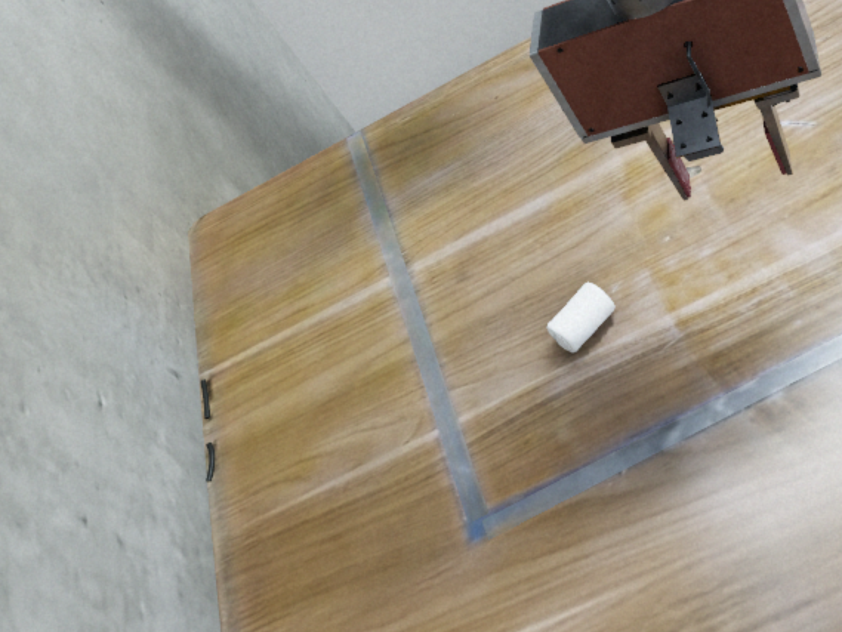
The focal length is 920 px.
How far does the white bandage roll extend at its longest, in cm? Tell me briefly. Probably 5.6 cm.
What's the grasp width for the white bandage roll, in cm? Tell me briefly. 3.0 cm, roughly.
